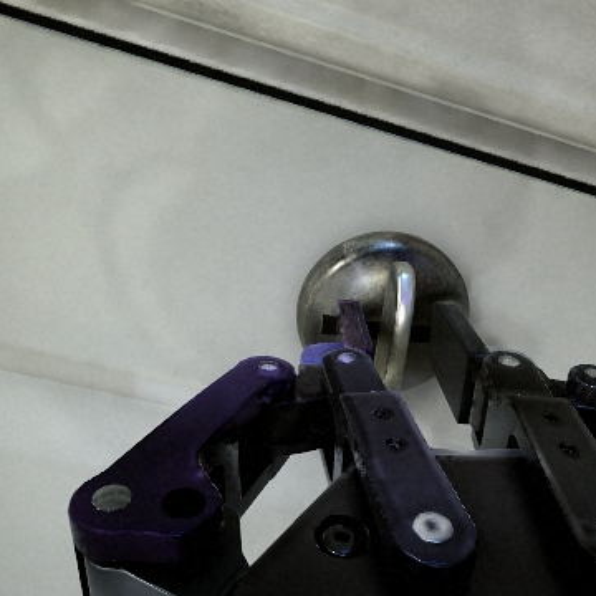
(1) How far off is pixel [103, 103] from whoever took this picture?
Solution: 0.161 m
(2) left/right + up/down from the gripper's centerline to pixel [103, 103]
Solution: left: 0.091 m / up: 0.071 m
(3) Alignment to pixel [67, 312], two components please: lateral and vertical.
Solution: left: 0.114 m / up: 0.001 m
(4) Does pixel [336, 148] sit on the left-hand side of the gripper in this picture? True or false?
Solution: true
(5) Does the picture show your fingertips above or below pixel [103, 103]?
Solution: below
